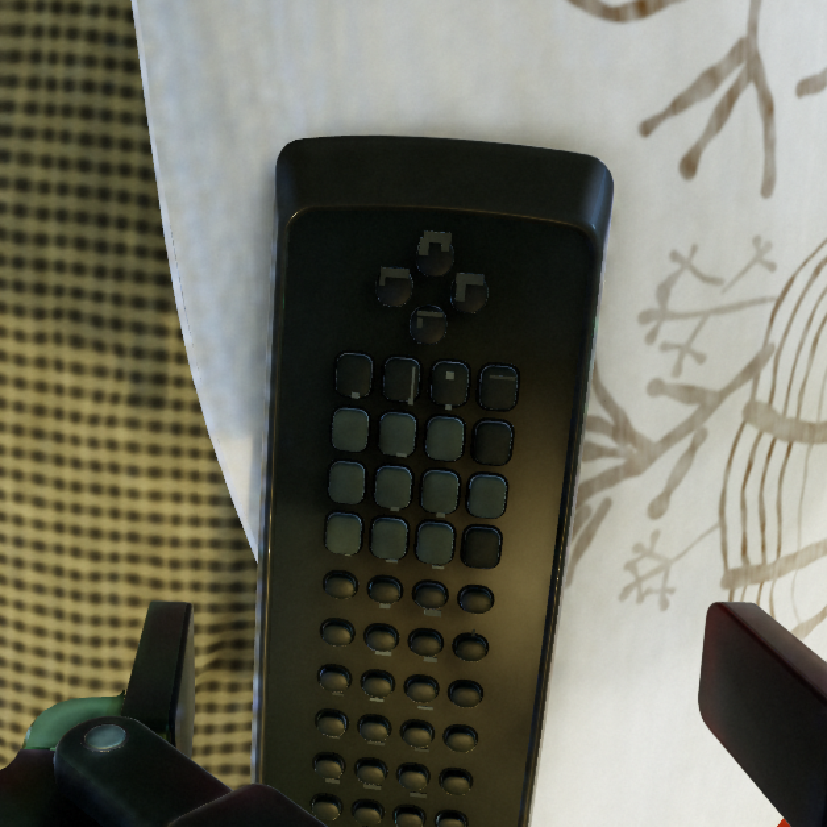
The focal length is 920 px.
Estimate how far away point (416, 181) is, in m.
0.14
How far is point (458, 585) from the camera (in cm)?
15.5
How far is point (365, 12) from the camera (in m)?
0.14
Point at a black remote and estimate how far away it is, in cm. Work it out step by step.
Pixel: (411, 535)
Edge pixels: (260, 475), (577, 491)
Size in pixels = sqrt((577 - 260)**2 + (491 - 475)**2) = 317 px
True size ~ 5.1 cm
Depth = focal length * true size / size in pixels = 920 * 5.1 / 317 = 14.8 cm
